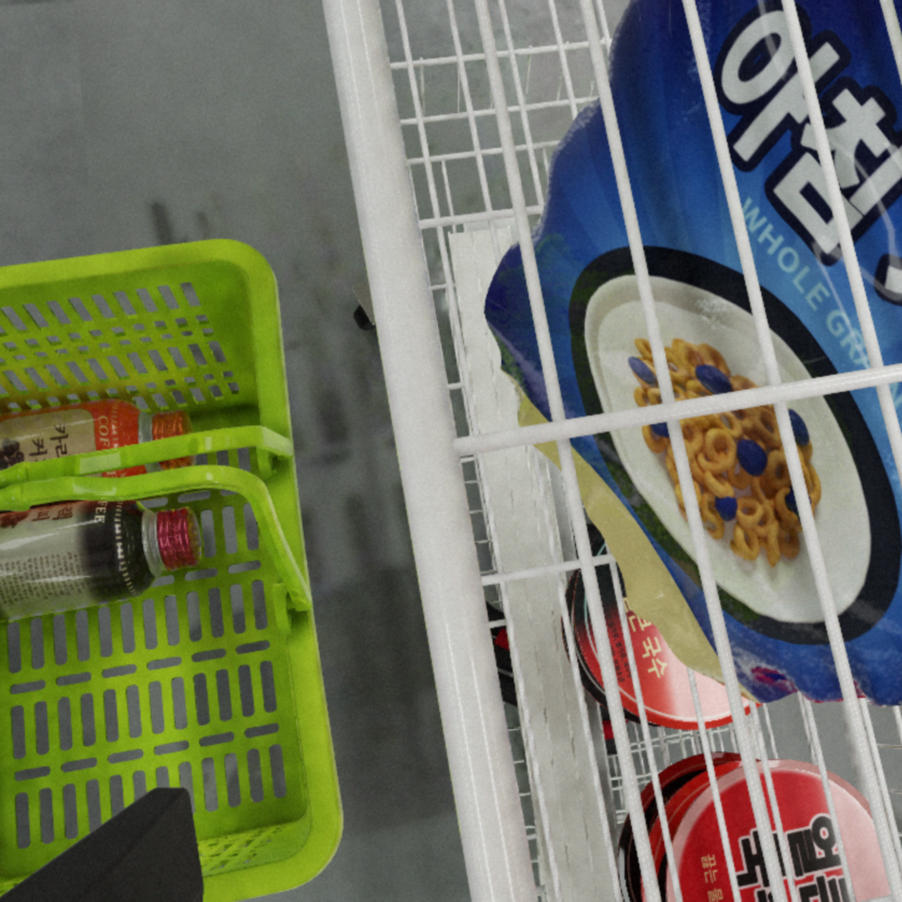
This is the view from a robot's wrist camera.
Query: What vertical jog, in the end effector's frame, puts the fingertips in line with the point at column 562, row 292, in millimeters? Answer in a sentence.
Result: The TCP, moving up or down in gripper coordinates to center on the point at column 562, row 292, needs to go 61 mm down.
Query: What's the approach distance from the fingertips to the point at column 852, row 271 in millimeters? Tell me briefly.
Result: 173 mm in the pointing direction.
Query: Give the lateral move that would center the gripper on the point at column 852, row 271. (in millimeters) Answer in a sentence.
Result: I'd say 57 mm right.
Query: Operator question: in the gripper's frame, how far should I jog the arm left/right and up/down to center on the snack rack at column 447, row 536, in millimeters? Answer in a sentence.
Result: It's 29 mm left and 40 mm down in the gripper's frame.
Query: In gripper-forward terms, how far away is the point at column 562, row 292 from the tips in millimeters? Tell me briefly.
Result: Estimated 325 mm.
